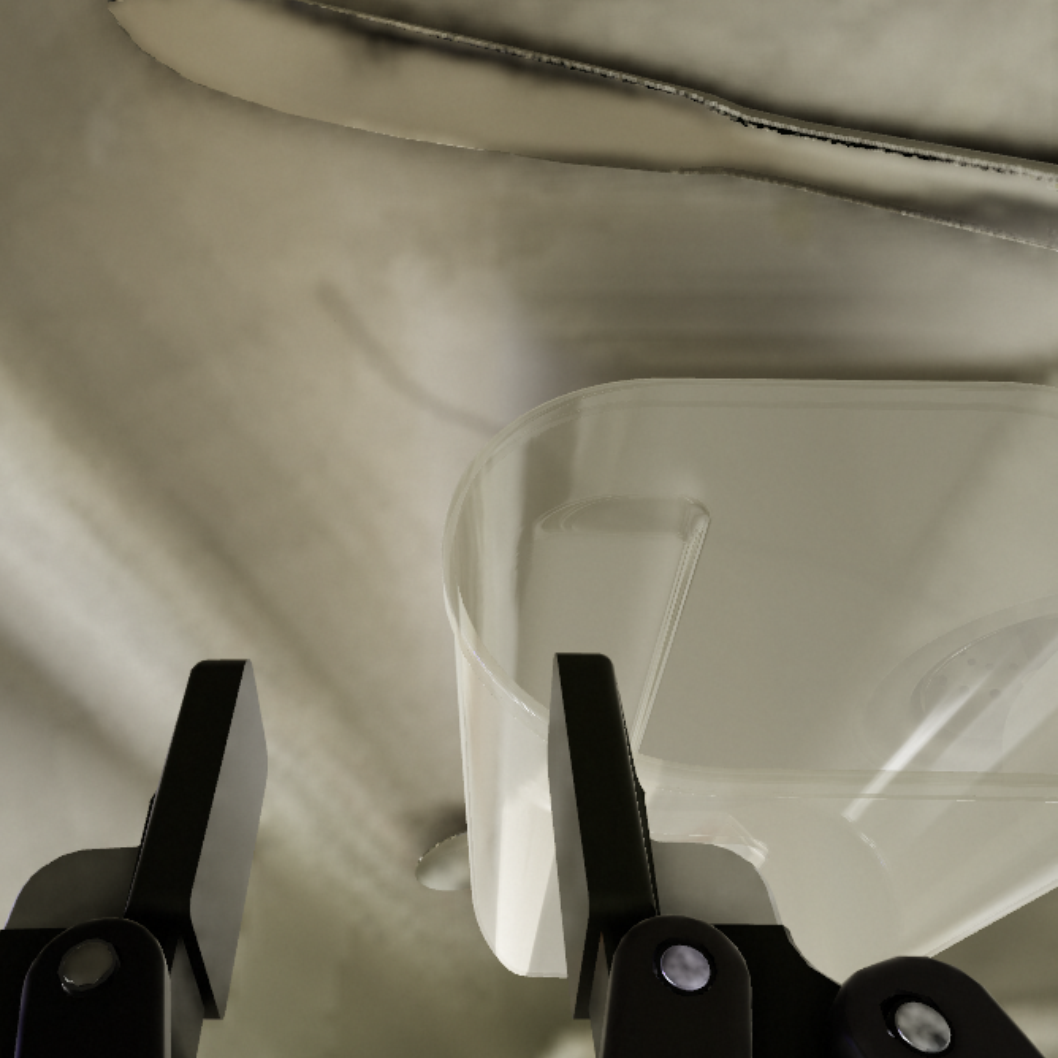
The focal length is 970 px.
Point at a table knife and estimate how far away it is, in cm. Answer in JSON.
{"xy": [368, 78], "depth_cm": 16.4}
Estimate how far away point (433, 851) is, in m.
0.399
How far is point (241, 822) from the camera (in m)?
0.115
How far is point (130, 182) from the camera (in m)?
0.184
